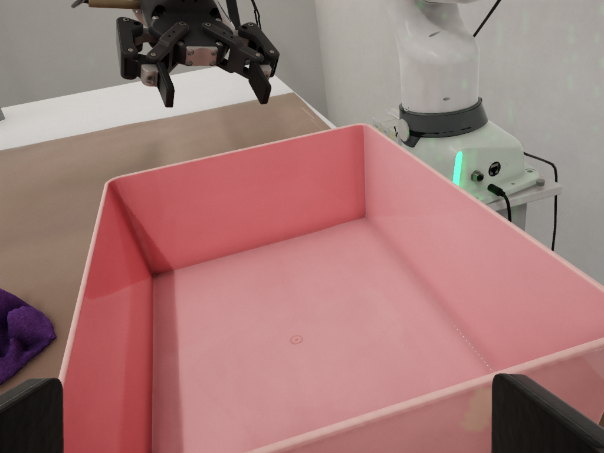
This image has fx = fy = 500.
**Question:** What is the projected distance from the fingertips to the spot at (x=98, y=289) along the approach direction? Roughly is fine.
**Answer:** 20 cm

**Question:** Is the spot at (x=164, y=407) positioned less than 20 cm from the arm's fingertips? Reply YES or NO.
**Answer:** NO

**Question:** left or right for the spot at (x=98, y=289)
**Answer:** left

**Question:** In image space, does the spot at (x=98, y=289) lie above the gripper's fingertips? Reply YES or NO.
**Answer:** YES

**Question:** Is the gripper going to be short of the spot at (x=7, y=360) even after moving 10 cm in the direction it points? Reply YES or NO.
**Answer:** YES

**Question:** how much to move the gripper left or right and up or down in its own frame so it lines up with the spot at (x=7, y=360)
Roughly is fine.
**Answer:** left 22 cm; down 6 cm

